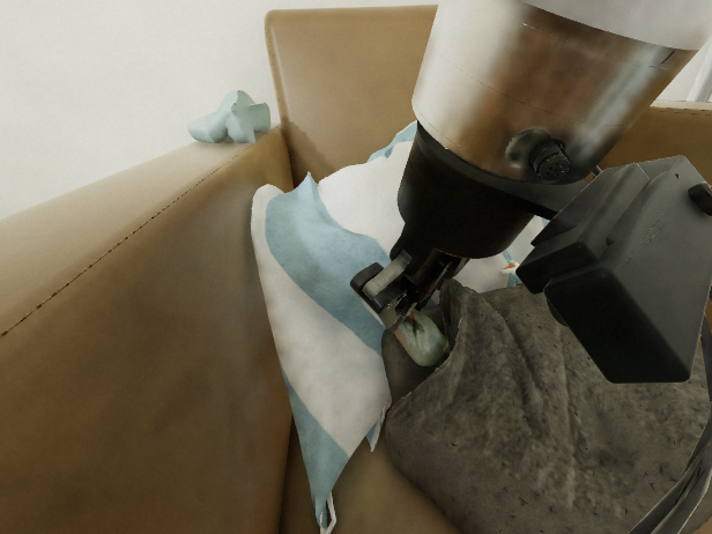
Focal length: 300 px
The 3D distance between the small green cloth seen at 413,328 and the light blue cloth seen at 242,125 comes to 10.8 in.
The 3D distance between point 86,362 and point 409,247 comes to 5.5 in.
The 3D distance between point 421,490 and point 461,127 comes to 10.7 in.
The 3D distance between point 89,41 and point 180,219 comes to 26.1 in.
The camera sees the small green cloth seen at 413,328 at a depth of 10.0 in.
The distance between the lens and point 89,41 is 22.1 in.
